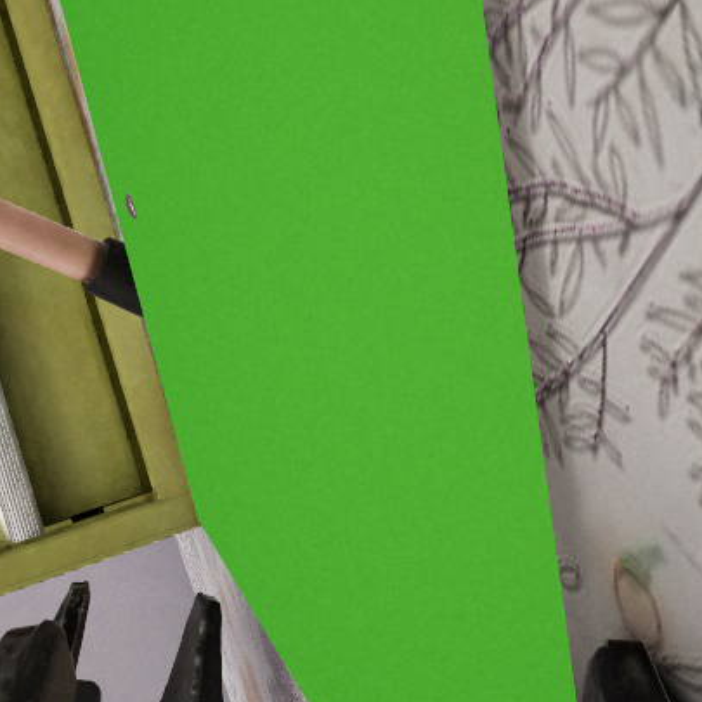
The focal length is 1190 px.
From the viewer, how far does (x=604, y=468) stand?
0.374ft

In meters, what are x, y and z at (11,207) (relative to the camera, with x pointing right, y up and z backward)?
(-0.098, 0.042, -0.342)

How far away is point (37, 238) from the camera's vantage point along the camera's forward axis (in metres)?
0.34

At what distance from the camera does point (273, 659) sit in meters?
0.41

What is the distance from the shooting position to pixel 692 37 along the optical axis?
8.0cm

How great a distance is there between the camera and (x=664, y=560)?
0.354 feet

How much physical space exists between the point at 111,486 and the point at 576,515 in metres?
0.39

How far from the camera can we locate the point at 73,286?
1.622ft

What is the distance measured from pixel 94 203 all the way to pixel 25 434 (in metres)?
0.10

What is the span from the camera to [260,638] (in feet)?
1.40

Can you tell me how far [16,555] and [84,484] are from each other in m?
0.04

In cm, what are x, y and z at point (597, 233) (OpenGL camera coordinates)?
(2.1, 1.0, -10.1)

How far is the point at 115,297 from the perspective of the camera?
35.6cm

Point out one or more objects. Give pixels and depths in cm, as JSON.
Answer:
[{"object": "bright green folder", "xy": [344, 356], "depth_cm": 17.5}]

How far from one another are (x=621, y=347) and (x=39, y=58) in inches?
16.52
